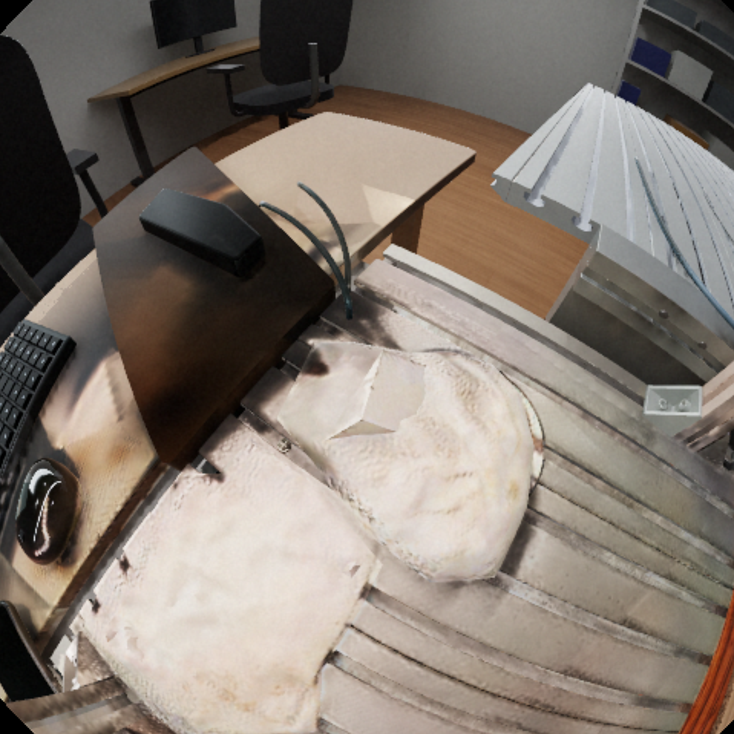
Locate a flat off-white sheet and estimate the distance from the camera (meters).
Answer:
[209, 563], 0.147 meters

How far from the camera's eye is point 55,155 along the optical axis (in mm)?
413

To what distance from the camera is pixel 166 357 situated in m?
0.209

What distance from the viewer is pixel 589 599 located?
13.7cm

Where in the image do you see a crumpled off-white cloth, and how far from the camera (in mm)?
(458, 454), 161 mm

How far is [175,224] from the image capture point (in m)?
0.255

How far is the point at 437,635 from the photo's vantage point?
0.471 feet

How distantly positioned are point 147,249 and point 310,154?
0.821 ft

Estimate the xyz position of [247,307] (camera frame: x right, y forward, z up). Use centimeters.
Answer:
(-8.4, 23.1, 4.2)

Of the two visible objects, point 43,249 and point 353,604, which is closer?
point 353,604

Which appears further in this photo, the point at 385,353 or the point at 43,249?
the point at 43,249

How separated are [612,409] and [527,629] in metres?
0.155

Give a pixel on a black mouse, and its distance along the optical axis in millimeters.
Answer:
(58,494), 152 millimeters

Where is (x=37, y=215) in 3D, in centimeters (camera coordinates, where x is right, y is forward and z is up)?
(-71.9, 45.6, 32.7)

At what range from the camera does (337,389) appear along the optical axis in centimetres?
18.6

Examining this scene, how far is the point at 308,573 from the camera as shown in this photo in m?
0.148

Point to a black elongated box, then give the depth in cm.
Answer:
(221, 233), 24.5 cm

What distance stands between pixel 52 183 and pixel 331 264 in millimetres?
761

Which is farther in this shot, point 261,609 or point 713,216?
point 713,216

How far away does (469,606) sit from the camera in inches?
5.62

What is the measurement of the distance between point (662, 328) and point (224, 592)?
30.9 cm
